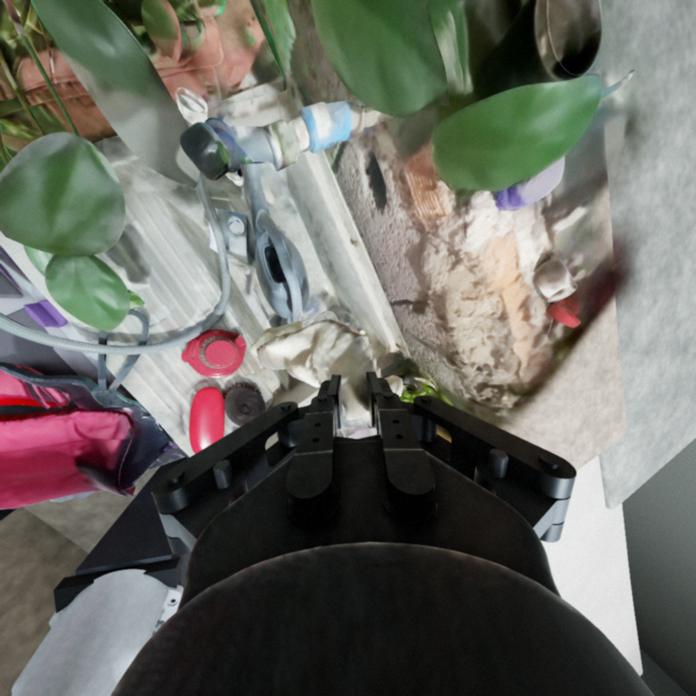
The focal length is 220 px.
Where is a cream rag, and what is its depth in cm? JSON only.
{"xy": [334, 338], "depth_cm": 16.5}
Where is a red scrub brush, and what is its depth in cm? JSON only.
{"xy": [201, 424], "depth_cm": 39.7}
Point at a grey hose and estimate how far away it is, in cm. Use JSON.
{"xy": [35, 336], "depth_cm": 28.6}
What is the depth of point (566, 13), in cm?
15.0
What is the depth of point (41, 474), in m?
0.38
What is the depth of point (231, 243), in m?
0.43
